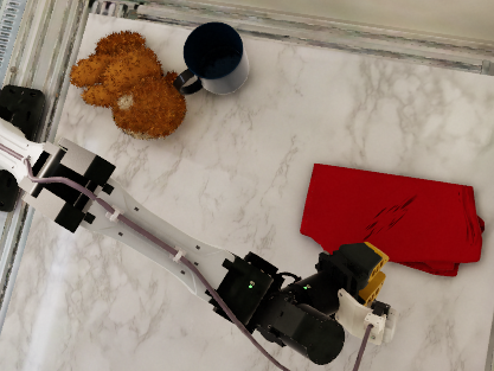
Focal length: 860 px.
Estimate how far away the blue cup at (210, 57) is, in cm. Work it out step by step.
True size: about 10.5 cm
Opposite edges: (209, 22), (211, 92)
Size in pixels = sqrt((211 - 209)^2 + (92 - 22)^2) = 70 px
Distance from the camera = focal length * true size / size in pixels = 860 * 10.5 / 70 = 129.0 cm
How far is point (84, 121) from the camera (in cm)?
135.8
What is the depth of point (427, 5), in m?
1.259
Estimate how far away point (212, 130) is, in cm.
132.3
